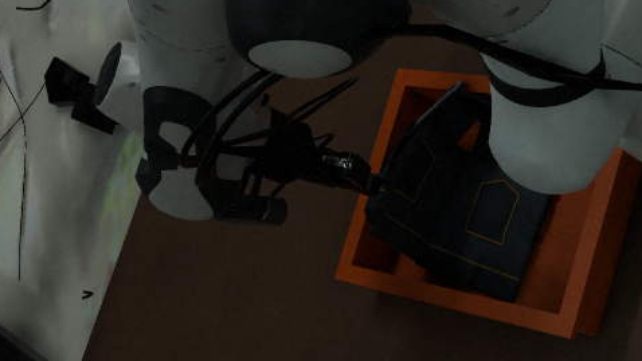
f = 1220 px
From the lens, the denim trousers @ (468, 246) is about 5 ft away.
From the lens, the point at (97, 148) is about 7 ft away.
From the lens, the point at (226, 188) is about 4 ft away.
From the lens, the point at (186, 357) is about 6 ft away.
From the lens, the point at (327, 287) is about 5 ft away.
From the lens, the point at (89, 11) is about 7 ft away.
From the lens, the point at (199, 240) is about 6 ft away.
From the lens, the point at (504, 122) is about 3 ft away.
